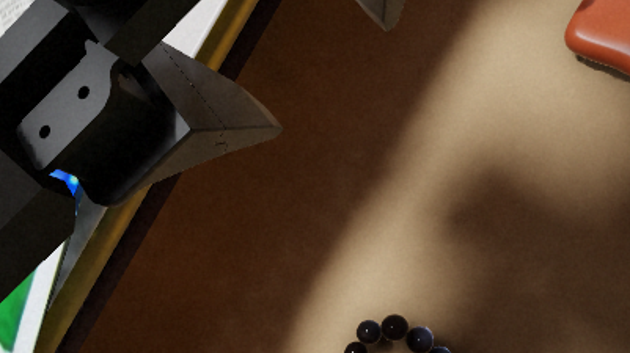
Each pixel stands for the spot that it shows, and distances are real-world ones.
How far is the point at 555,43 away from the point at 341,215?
126 mm

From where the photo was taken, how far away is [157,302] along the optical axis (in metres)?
0.418

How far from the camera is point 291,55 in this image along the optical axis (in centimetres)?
42.6

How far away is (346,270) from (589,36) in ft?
0.489

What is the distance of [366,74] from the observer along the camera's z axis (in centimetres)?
40.6

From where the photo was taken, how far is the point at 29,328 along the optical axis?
0.266 meters

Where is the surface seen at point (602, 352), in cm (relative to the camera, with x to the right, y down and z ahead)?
(11.4, 7.0, 33.5)

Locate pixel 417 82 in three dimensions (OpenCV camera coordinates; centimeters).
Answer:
(4.9, -4.6, 39.5)

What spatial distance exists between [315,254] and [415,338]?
7.1 cm

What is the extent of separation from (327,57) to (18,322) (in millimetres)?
218

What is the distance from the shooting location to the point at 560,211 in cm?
35.5

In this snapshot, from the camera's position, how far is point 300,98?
417mm

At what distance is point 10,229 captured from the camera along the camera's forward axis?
15.5 cm

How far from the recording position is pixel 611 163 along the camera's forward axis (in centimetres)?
35.2

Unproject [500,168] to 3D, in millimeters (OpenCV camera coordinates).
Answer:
(82, -4, 369)

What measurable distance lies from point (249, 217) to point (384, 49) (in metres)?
0.110

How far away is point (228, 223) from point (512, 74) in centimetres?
15.9

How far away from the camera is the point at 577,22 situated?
353 millimetres
